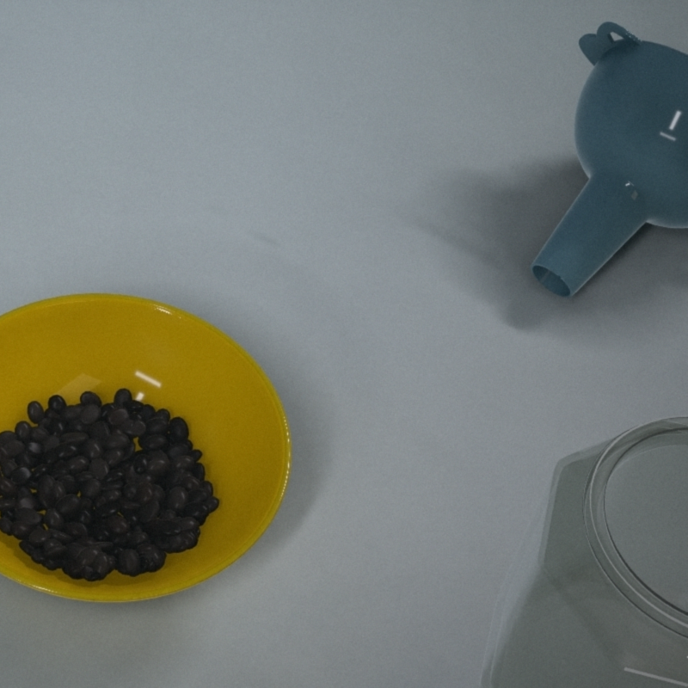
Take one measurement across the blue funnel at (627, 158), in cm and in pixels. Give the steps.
True size ≈ 10.4 cm
Edge pixels: (605, 262), (652, 42)
Size in the image = √((652 - 605)² + (262 - 42)²) = 225 px
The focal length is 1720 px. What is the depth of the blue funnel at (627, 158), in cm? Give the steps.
Depth = focal length · true size / size in the image = 1720 · 10.4 / 225 = 79.5 cm
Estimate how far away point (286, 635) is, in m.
0.70
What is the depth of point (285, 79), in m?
0.91
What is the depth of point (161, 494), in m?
0.72
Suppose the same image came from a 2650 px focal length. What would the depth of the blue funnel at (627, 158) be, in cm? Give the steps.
Depth = focal length · true size / size in the image = 2650 · 10.4 / 225 = 122.5 cm
